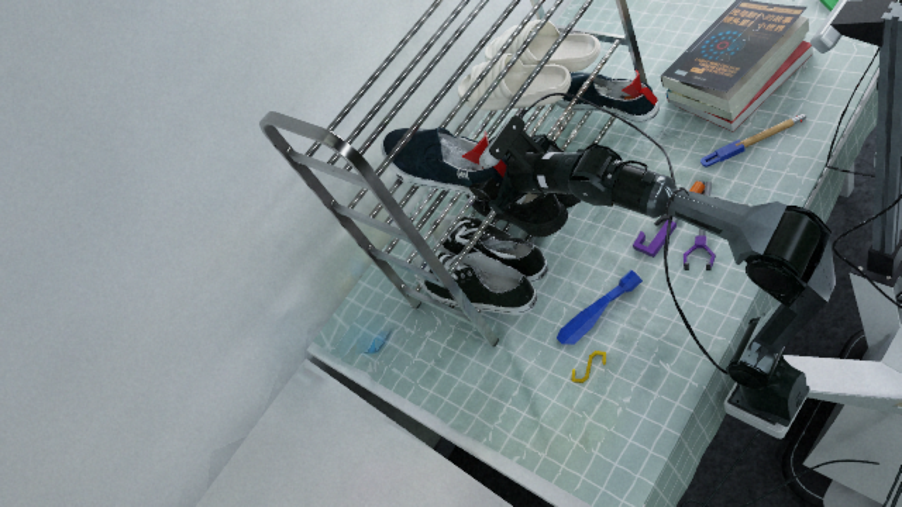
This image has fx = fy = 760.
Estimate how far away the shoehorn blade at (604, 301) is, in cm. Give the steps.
True size ≈ 19.3 cm
Edge pixels: (561, 342), (636, 273)
Apparent size = √((636 − 561)² + (342 − 273)²) = 102 px
Distance from the camera = focal length × true size ÷ apparent size = 760 × 19.3 ÷ 102 = 143.8 cm
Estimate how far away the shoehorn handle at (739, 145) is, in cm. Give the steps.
True size ≈ 22.0 cm
Edge pixels: (701, 163), (805, 116)
Apparent size = √((805 − 701)² + (163 − 116)²) = 114 px
Distance from the camera = focal length × true size ÷ apparent size = 760 × 22.0 ÷ 114 = 146.7 cm
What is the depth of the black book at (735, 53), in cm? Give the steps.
True size ≈ 27.2 cm
Edge pixels: (691, 98), (784, 5)
Apparent size = √((784 − 691)² + (98 − 5)²) = 132 px
Distance from the camera = focal length × true size ÷ apparent size = 760 × 27.2 ÷ 132 = 156.6 cm
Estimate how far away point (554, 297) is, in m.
1.511
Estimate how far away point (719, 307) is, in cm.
136.6
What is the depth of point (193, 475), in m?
1.550
